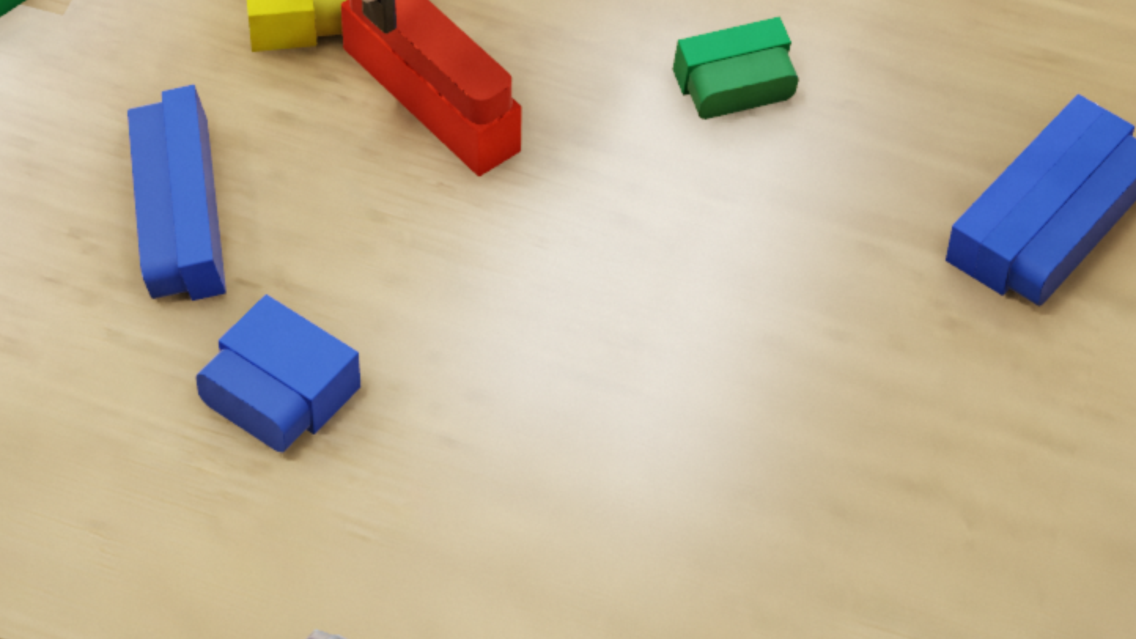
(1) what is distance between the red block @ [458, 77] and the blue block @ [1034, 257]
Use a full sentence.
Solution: In the real scene, the red block @ [458, 77] and the blue block @ [1034, 257] are separated by 1.1 feet, point to point.
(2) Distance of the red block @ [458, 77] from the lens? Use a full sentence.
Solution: From the lens, the red block @ [458, 77] is about 4.9 feet away.
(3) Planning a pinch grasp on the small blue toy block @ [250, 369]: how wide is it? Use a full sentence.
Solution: A gripper closing on the small blue toy block @ [250, 369] needs an opening of about 0.2 feet.
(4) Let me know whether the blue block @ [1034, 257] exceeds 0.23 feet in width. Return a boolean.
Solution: false
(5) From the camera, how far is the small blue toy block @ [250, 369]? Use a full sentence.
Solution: The photo places the small blue toy block @ [250, 369] at a depth of 4.6 feet.
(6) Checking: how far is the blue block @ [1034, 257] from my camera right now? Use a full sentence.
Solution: The distance between the camera and the blue block @ [1034, 257] comes out to 4.8 feet.
